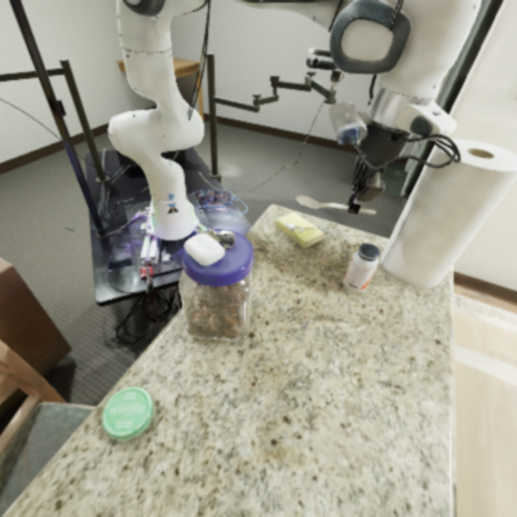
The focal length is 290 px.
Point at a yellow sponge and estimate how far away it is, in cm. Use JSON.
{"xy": [304, 237], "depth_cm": 73.3}
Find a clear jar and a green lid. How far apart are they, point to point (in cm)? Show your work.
Clear jar: pixel (206, 303), depth: about 45.7 cm
Green lid: pixel (129, 410), depth: about 42.8 cm
Difference in the image plane: about 18.9 cm
Depth difference = 45.7 - 42.8 = 2.9 cm
Total distance = sqrt(difference in the image plane^2 + depth difference^2) = sqrt(18.9^2 + 2.9^2) = 19.1 cm
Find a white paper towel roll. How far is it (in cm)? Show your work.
Location: (434, 243)
Edges: (416, 187), (476, 232)
Size in the image = sqrt((476 - 416)^2 + (232 - 187)^2) = 75 px
Actual size: about 13.5 cm
Depth = focal length * actual size / size in the image = 290 * 13.5 / 75 = 52.2 cm
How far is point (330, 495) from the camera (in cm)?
37.6
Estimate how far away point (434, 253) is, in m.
0.580
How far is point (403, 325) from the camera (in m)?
0.573
